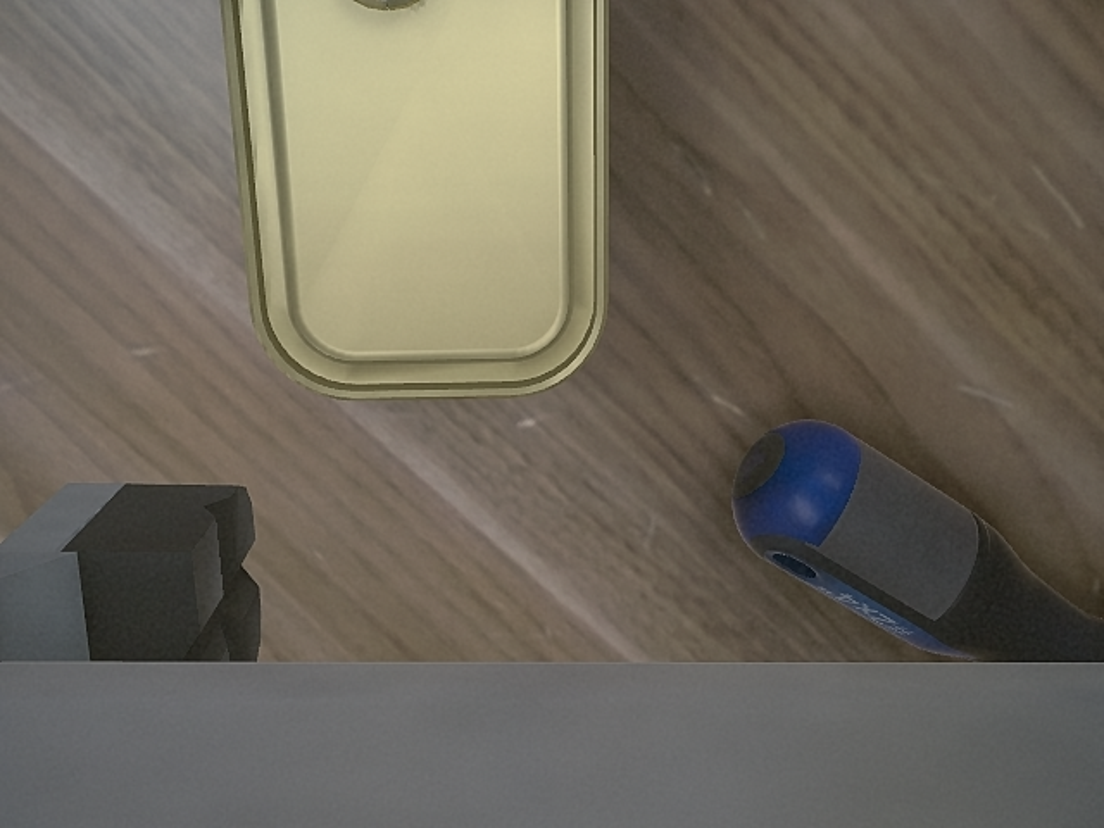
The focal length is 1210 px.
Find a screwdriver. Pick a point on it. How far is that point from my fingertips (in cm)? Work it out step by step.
Where the fingertips would meet: pixel (697, 557), depth ≈ 10.7 cm
Screwdriver: pixel (825, 509), depth ≈ 25.3 cm
Forward = object depth − fingertip depth = 25.3 − 10.7 = 14.6 cm
Right of the fingertips ≈ 4.4 cm
Down from the fingertips ≈ 0.7 cm
Straight-line distance = √(forward² + right² + down²) = √(14.6² + 4.4² + 0.7²) = 15.3 cm
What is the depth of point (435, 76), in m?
0.18
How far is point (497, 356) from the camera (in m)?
0.19
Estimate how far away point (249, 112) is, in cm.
18.2
